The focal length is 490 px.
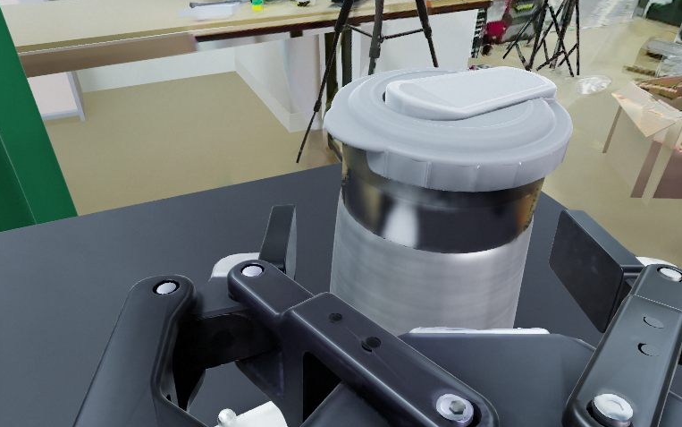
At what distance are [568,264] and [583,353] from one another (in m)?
0.063

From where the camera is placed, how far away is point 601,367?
0.271 feet

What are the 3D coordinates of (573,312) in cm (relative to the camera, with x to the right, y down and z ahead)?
(21.1, 9.0, 44.3)

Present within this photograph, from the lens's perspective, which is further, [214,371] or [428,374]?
[214,371]

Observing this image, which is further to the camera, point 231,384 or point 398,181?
point 231,384

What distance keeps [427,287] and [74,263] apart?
16.95 inches

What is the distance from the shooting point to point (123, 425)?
0.075m

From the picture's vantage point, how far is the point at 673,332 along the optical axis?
0.092 meters

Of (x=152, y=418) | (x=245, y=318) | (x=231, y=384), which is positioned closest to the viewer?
(x=152, y=418)

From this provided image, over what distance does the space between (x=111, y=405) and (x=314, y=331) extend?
35mm

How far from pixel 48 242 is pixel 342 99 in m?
0.460

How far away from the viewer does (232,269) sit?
0.379ft

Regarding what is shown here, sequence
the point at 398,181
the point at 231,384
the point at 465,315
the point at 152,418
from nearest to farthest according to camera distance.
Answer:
the point at 152,418
the point at 398,181
the point at 465,315
the point at 231,384

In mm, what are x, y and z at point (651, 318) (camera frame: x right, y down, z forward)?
(60, 20, 95)

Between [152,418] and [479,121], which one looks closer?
[152,418]

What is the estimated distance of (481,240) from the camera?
0.169 m

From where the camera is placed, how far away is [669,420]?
81mm

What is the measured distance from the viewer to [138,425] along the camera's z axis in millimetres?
75

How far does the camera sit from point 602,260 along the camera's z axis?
13.4 cm

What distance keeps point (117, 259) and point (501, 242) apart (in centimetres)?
43.0

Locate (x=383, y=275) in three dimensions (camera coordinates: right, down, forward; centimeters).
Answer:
(1.6, 2.3, 18.4)

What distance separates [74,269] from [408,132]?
0.440m

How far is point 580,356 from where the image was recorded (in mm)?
94
